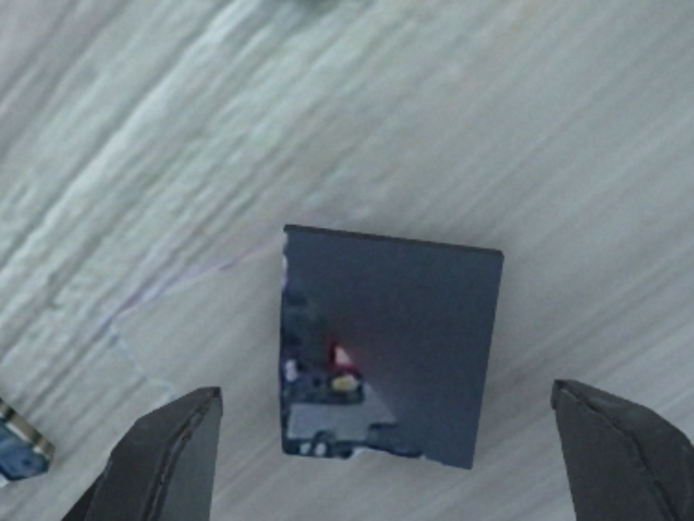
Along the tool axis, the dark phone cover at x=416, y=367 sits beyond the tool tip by 1 inch.
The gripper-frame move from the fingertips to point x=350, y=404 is 0 inches to the left, 1 inch down and 1 inch forward.
